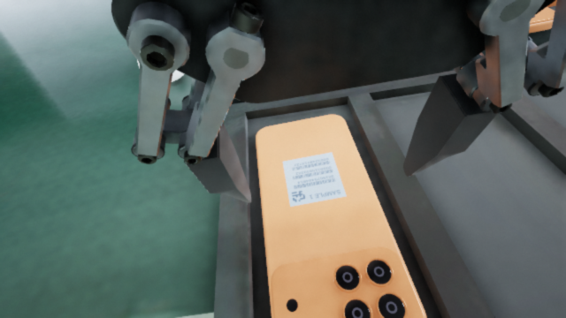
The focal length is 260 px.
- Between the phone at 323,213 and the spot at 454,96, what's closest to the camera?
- The spot at 454,96
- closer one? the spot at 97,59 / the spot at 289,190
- The spot at 289,190
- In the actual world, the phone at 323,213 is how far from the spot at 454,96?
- 9.9 centimeters
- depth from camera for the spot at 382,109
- 23.2 centimeters
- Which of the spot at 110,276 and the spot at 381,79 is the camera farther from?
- The spot at 110,276
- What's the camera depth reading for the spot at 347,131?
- 20.8 centimeters
